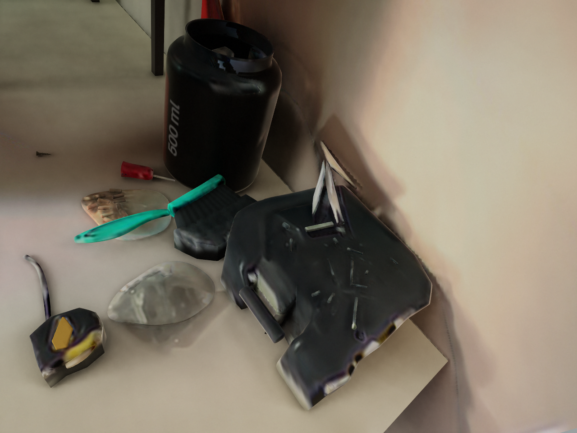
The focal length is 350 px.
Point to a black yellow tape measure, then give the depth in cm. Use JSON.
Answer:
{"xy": [56, 349], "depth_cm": 32.6}

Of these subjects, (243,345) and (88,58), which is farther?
(88,58)

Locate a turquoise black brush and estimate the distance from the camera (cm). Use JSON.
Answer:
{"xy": [202, 210], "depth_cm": 48.1}

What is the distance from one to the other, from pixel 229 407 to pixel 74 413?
144 millimetres

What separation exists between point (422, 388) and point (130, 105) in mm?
663

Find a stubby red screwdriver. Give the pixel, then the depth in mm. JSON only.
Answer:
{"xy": [134, 173], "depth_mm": 528}

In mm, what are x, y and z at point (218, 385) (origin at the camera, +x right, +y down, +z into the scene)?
(-75, 181, 379)

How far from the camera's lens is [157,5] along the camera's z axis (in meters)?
0.655

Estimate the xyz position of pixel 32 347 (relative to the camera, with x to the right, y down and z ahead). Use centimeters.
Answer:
(-25.7, 13.2, 35.5)

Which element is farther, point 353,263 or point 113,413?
point 353,263

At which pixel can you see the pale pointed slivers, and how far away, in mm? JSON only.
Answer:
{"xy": [335, 210], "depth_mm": 442}

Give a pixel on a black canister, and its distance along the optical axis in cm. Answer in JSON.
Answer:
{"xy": [203, 89], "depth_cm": 43.3}

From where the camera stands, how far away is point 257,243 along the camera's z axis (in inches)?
15.98

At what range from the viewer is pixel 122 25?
2.833ft

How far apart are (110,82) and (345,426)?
0.709 meters

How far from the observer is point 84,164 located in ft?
1.755

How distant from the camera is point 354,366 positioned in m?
0.351

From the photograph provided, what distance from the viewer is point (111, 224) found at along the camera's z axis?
42.9cm

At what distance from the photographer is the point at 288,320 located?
0.418 m

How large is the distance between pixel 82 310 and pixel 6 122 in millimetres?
384

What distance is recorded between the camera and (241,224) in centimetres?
40.7

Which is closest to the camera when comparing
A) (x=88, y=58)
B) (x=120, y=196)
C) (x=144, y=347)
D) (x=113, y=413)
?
(x=113, y=413)
